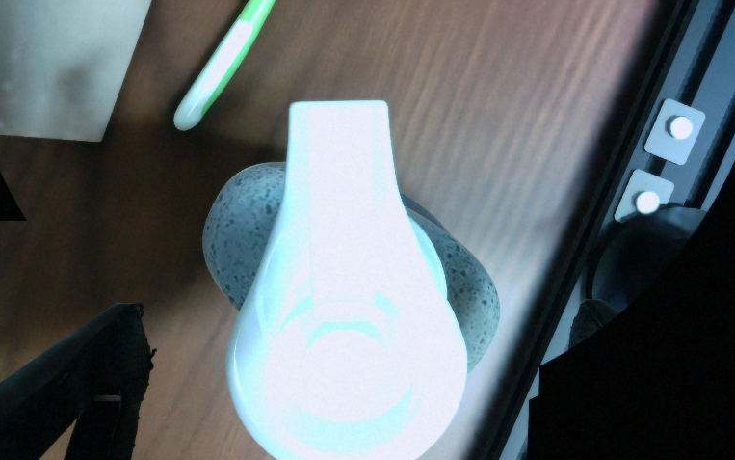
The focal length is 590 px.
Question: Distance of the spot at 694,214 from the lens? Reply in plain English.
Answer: The spot at 694,214 is at a depth of 220 mm.

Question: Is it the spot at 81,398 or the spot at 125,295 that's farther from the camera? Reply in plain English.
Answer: When the spot at 81,398 and the spot at 125,295 are compared by camera distance, the farther is the spot at 125,295.

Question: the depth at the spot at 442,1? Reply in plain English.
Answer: Relative to the camera, the spot at 442,1 sits at a depth of 236 mm.

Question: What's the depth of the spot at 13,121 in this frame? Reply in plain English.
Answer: The spot at 13,121 is at a depth of 176 mm.

